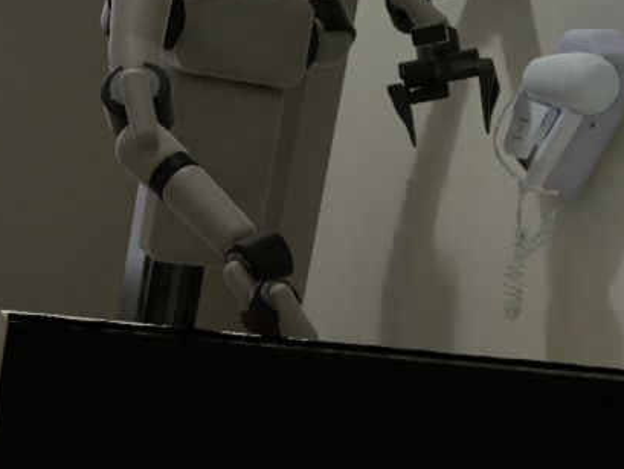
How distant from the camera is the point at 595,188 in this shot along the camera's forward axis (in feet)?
5.923

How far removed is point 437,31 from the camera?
170.2 centimetres

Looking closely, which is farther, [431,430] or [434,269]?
[434,269]

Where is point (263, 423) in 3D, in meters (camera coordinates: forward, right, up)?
(1.390, -0.048, -0.186)

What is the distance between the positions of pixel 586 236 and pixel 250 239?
45.8cm

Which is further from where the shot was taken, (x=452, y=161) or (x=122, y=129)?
(x=452, y=161)

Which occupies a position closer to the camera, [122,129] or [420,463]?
[420,463]

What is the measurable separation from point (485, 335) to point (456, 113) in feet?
1.179

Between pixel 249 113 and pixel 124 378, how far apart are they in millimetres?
790

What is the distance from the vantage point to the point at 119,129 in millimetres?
1757

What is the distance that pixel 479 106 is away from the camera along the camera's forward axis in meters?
2.095

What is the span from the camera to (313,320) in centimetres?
255.1

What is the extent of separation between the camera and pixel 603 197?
1788 mm

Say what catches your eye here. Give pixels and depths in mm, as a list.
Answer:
- white wall hair dryer (557, 153): 1766 mm

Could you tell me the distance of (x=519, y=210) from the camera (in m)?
1.820

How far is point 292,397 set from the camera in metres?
1.397

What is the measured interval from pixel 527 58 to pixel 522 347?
40.6cm

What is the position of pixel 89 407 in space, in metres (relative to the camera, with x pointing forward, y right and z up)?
(1.319, -0.209, -0.162)
